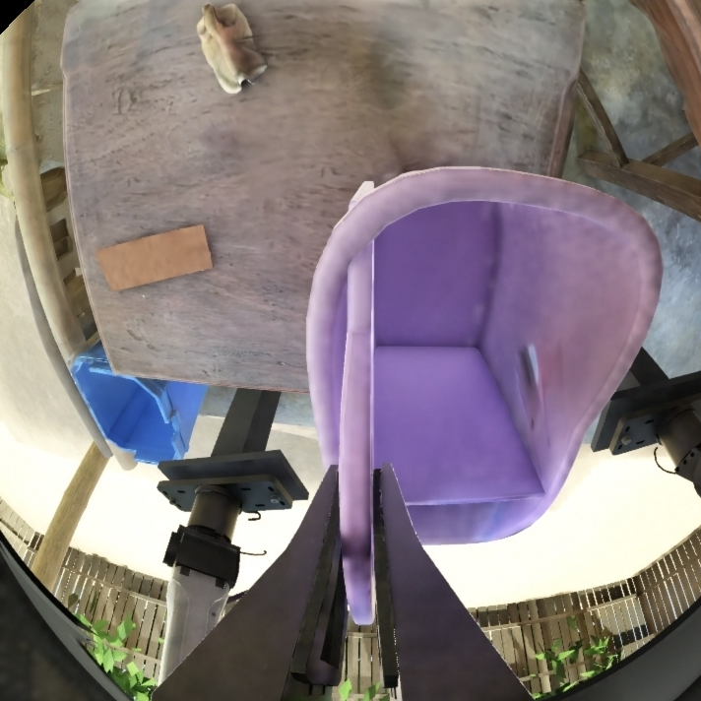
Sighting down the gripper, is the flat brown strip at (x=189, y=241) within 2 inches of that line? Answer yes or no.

no

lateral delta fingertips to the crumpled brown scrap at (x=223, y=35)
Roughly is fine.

left 4 inches

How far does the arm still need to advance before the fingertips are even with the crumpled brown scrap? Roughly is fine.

7 inches

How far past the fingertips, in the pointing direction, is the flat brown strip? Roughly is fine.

8 inches

